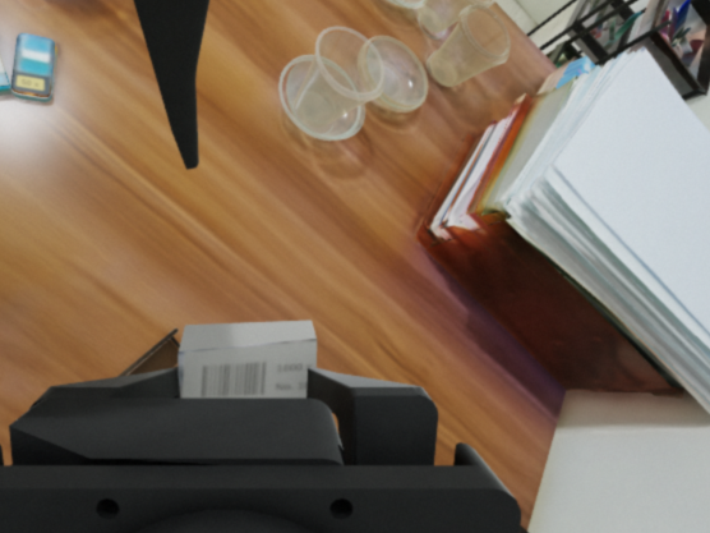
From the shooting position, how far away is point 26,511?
2.43 inches

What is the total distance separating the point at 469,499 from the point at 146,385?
86mm

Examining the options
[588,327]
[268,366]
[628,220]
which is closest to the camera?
[268,366]

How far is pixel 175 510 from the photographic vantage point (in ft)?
0.22

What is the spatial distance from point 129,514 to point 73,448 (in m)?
0.02

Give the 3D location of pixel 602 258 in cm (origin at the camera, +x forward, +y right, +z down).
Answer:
(50.5, 23.3, -0.8)

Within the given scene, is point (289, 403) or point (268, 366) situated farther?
point (268, 366)

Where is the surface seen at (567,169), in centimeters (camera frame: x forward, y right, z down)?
(48.5, 19.6, -9.7)

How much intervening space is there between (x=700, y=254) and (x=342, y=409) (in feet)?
1.85

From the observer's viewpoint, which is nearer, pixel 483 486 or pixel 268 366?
pixel 483 486

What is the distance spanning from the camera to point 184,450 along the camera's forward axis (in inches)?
3.11

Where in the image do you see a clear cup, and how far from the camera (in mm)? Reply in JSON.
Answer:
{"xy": [356, 74], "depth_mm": 526}

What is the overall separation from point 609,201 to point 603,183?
0.02m

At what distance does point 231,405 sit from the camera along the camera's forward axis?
0.304 feet

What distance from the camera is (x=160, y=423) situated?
0.279ft

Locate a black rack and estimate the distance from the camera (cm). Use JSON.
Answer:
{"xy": [695, 13], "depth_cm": 119.2}

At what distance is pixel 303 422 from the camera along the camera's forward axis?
8.9cm

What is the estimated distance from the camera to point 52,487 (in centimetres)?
6.2

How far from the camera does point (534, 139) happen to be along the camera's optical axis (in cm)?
55.5
